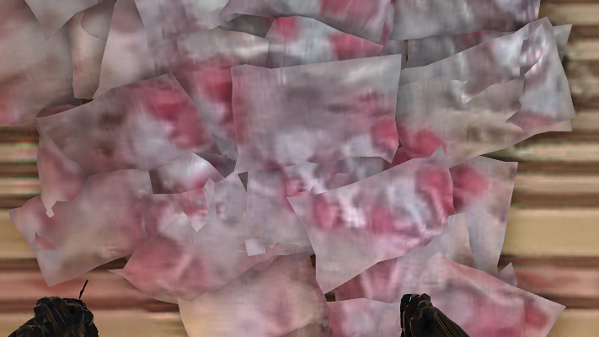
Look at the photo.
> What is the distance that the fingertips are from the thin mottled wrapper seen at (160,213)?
10.4 centimetres
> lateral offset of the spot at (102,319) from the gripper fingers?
4.9 centimetres to the left
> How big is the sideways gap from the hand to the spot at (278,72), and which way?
0.5 centimetres to the right
